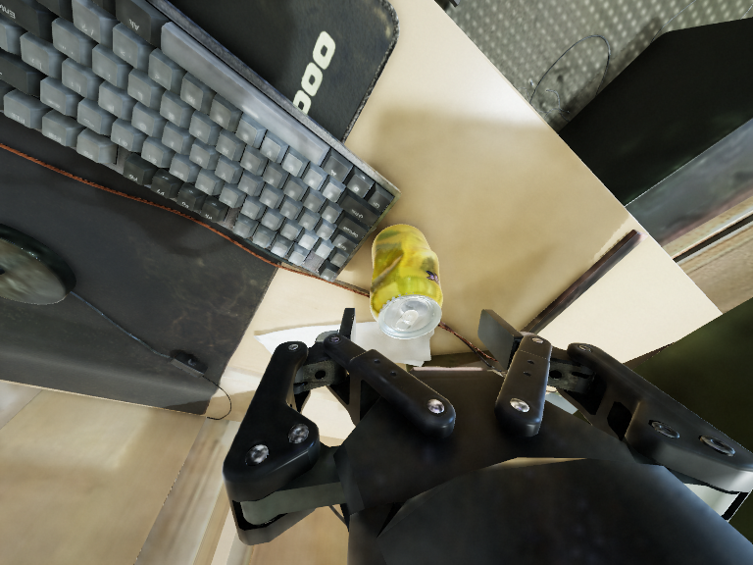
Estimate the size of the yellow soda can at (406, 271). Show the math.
Physical size ≈ 12.0 cm
Edges: (406, 224), (406, 339)
Apparent size = 339 - 224 = 115 px
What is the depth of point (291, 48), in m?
0.169
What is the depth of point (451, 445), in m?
0.064
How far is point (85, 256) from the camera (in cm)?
28.4
